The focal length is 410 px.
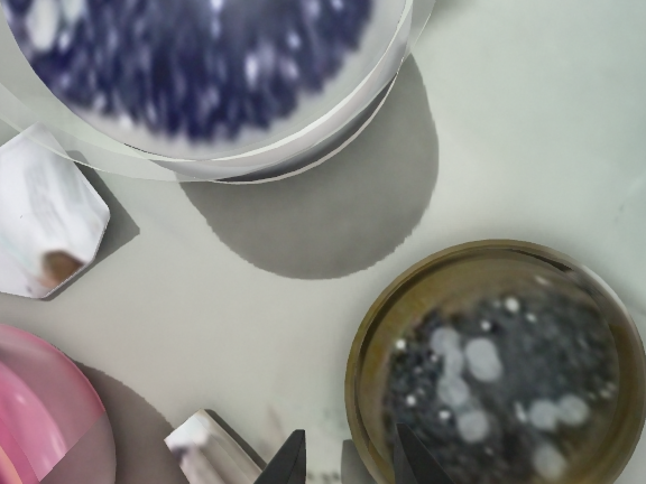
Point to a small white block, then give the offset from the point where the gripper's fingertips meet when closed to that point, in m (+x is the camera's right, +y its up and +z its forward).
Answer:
(43, 220), offset (-0.108, 0.065, 0.040)

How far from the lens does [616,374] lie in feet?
0.47

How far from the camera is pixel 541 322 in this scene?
14.4 centimetres

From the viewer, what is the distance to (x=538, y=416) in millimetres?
146

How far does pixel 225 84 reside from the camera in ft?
0.29

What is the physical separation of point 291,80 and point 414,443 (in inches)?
3.49

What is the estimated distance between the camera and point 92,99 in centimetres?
9.5

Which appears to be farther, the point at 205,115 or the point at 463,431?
the point at 463,431

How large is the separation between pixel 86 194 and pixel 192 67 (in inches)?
3.18

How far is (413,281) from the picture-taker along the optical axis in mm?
148

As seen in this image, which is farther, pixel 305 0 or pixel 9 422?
pixel 9 422

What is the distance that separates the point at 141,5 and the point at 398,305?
0.12 meters

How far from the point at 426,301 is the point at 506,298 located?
0.03 metres

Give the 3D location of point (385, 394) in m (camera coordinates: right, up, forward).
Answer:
(0.024, -0.057, 0.150)

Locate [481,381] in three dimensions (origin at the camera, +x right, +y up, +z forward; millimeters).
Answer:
(59, -51, 146)

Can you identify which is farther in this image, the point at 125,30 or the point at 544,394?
the point at 544,394

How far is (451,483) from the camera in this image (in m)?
0.08

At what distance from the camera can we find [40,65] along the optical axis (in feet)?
0.31
